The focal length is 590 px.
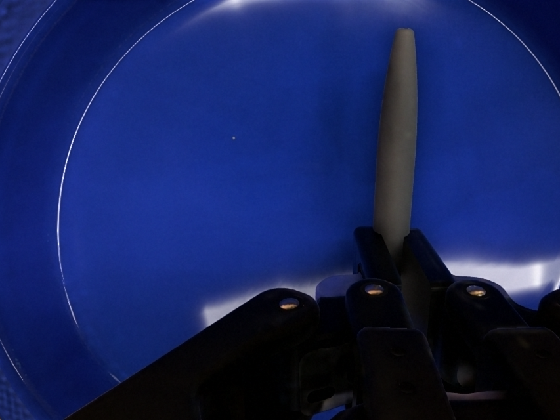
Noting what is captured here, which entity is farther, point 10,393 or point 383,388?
point 10,393

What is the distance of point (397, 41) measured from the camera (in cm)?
14.4

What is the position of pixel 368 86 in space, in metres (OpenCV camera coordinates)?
(0.026, -0.036, 0.172)

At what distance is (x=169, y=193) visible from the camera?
18.2cm

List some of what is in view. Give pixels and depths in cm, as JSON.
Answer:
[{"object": "grey pen", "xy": [393, 150], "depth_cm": 15.0}]

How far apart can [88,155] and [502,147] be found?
0.408 feet

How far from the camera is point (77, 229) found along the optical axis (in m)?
0.18

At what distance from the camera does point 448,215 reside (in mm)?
188

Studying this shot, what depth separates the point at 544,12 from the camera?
157 mm

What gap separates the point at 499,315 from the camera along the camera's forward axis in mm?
115

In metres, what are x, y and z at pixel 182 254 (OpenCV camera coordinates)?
(-0.031, 0.014, 0.189)

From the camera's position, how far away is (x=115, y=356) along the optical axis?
0.20 metres

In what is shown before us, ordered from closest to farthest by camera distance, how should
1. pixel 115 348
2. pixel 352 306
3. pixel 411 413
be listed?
pixel 411 413
pixel 352 306
pixel 115 348

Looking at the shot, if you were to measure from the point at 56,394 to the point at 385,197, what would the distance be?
116 mm

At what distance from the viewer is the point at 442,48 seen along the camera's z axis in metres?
0.17

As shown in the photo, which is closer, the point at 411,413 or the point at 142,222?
the point at 411,413

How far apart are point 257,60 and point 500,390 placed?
0.11 m

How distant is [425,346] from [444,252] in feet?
0.33
